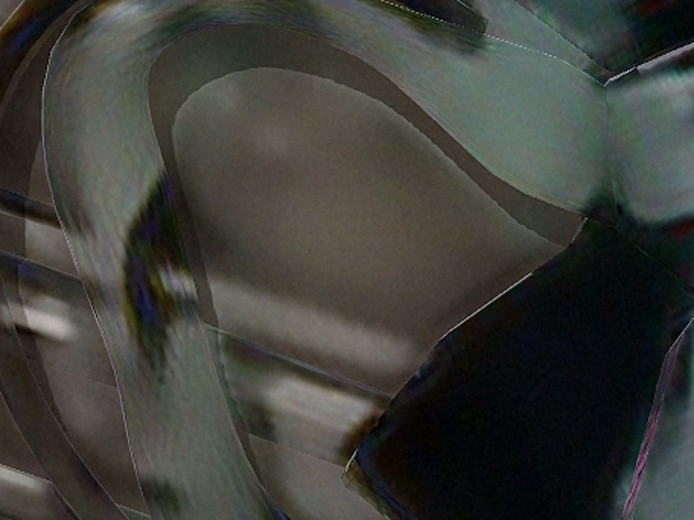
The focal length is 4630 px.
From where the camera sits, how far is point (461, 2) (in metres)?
0.65

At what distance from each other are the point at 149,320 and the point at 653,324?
71 mm

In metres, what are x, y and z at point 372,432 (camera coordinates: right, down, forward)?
(0.003, 0.023, 0.603)

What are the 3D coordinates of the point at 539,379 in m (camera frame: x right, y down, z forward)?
(0.025, 0.016, 0.611)

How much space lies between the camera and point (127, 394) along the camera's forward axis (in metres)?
0.59

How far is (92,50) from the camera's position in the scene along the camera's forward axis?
24.22 inches

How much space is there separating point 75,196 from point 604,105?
77 mm

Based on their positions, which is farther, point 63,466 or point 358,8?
point 358,8

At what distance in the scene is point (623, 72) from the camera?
2.113ft

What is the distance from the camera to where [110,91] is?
0.61 m

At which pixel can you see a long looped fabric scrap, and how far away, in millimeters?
[475,99], 628 millimeters

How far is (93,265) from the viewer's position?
0.60 metres

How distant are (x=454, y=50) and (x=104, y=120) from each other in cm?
5.2

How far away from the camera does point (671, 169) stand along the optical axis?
625 millimetres

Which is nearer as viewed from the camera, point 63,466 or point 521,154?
point 63,466

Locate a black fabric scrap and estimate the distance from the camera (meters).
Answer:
[525, 373], 0.611 meters

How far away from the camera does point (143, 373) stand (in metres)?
0.59

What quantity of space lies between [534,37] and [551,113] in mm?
18
